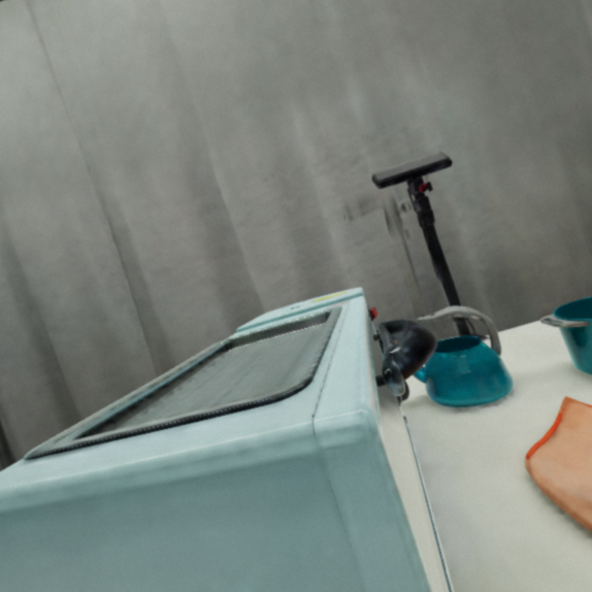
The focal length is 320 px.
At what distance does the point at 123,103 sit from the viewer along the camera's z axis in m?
1.041

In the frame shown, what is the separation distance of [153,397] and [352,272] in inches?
27.43

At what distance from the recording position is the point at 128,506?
111mm

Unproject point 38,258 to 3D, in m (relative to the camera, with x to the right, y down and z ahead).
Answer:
(-0.886, -0.131, 1.091)

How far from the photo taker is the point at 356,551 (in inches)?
3.78

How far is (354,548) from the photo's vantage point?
96 mm

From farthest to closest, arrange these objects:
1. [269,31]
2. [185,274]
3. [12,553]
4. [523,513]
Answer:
[185,274] → [269,31] → [523,513] → [12,553]

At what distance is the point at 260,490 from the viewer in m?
0.100

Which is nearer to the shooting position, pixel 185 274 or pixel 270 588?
pixel 270 588

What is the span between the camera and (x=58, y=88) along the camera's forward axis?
1.077 meters

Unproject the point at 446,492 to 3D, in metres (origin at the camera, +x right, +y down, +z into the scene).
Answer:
(0.149, 0.195, 0.325)

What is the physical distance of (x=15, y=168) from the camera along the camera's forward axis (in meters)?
1.076

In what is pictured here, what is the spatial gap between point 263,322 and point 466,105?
73.2cm

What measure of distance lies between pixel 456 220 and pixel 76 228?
1187mm

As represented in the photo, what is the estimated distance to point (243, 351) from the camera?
322 mm

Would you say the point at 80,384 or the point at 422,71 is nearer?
the point at 422,71

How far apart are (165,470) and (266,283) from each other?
88.2 centimetres

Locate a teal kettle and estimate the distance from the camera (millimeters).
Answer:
(453, 364), 467 millimeters
